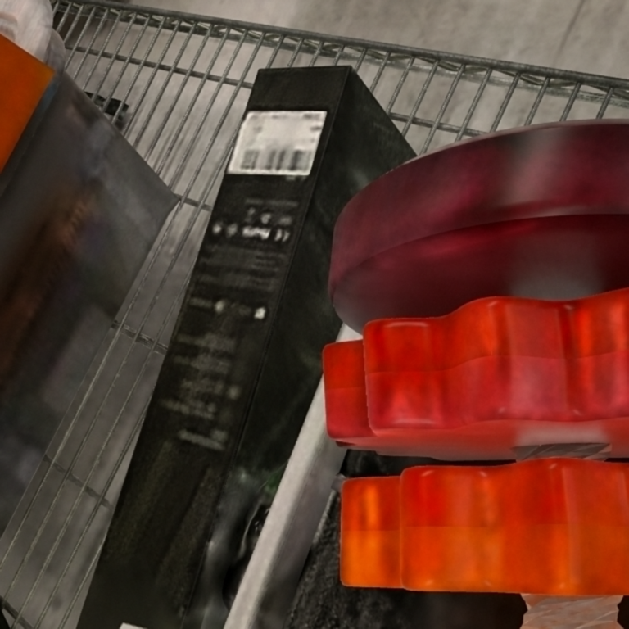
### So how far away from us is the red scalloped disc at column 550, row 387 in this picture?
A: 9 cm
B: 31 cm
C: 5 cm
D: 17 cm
D

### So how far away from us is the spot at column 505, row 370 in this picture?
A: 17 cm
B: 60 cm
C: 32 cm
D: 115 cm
A

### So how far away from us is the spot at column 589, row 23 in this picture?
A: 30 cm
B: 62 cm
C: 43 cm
B

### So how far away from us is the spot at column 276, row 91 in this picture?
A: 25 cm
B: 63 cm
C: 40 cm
C

